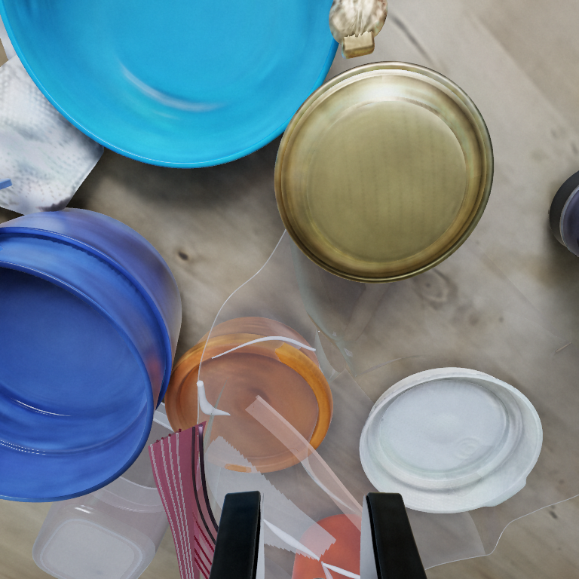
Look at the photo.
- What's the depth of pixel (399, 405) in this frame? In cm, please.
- 28.1 cm
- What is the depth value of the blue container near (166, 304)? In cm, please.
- 22.0 cm
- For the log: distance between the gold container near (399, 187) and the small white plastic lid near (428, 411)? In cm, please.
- 15.9 cm
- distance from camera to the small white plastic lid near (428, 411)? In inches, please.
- 11.1 in
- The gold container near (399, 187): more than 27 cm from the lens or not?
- No
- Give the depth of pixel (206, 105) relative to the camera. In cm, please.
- 21.3 cm
